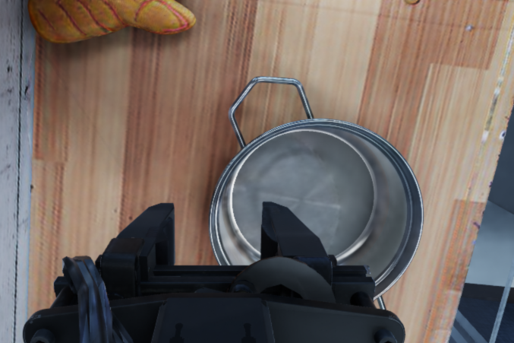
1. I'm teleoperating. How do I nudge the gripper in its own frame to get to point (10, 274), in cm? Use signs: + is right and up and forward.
(-11.0, -4.0, 2.7)
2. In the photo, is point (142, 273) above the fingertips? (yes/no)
No.
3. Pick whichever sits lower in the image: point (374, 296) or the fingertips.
Point (374, 296).
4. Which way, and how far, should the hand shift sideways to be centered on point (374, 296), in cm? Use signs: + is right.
7.7
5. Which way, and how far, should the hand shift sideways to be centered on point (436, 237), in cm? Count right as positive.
12.2
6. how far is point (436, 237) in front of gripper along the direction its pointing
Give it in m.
0.043
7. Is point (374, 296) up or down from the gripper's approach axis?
down
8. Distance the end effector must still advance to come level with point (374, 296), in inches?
0.5
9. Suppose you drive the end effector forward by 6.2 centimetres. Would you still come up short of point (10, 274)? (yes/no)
No.
